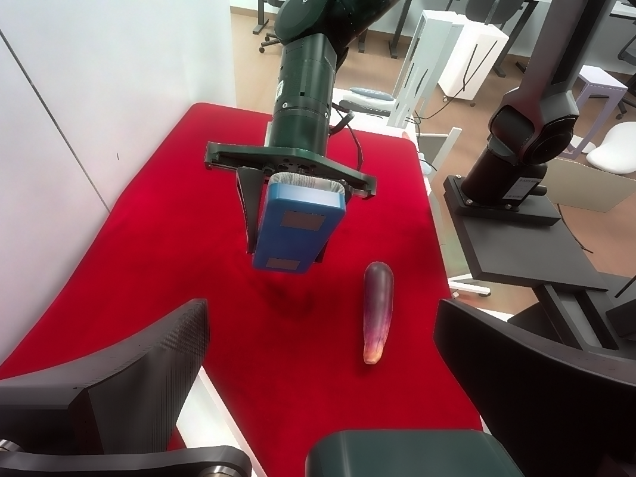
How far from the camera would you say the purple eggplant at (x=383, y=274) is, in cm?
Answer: 42.3
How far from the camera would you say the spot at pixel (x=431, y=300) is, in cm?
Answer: 46.2
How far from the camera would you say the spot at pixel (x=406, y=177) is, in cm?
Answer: 66.1
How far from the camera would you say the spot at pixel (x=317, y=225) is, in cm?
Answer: 20.3
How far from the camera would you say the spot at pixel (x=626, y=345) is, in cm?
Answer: 41.8
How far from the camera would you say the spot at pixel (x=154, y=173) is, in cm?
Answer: 53.4
